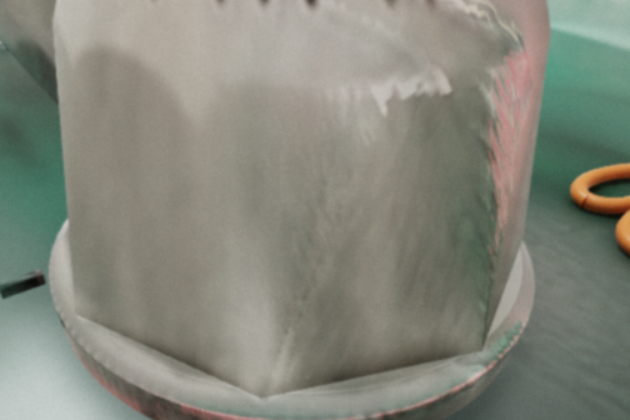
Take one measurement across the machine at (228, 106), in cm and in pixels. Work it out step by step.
Real size ≈ 12.2 cm
Opposite edges: (43, 89), (536, 136)
Size in the image = √((536 − 43)² + (136 − 89)²) = 495 px
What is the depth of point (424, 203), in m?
0.125
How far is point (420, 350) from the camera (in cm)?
14.7
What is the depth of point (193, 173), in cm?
12.0
